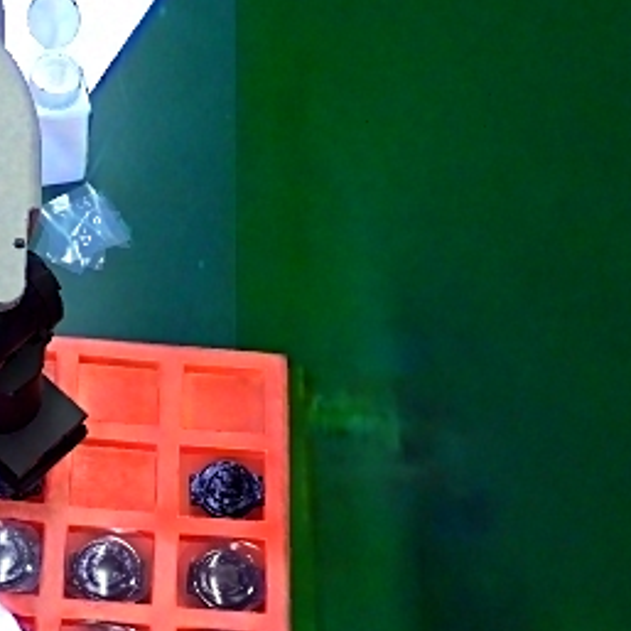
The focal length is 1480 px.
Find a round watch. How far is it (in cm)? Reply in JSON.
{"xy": [232, 565], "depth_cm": 107.0}
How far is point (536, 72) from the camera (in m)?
1.351
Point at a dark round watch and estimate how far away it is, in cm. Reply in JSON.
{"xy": [236, 484], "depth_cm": 110.4}
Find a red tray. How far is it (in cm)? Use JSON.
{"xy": [212, 408], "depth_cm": 115.1}
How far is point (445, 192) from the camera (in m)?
1.278
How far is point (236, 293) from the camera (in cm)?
121.9
